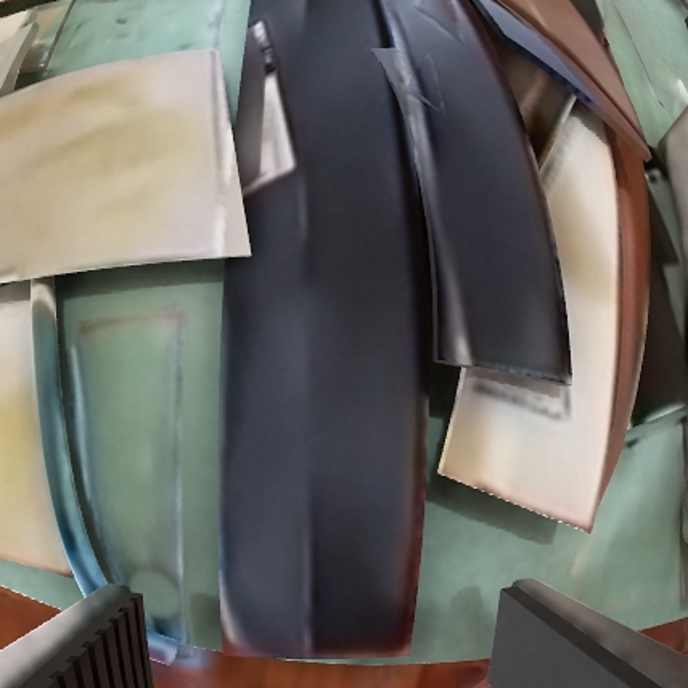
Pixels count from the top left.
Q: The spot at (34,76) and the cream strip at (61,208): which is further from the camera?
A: the spot at (34,76)
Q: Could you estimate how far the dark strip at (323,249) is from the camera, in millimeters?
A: 101 millimeters
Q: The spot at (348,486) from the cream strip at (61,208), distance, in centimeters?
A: 10.7 centimeters
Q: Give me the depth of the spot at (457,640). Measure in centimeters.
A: 9.7 centimeters
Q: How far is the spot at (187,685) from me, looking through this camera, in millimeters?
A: 89 millimeters
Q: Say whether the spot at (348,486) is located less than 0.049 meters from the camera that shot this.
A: no
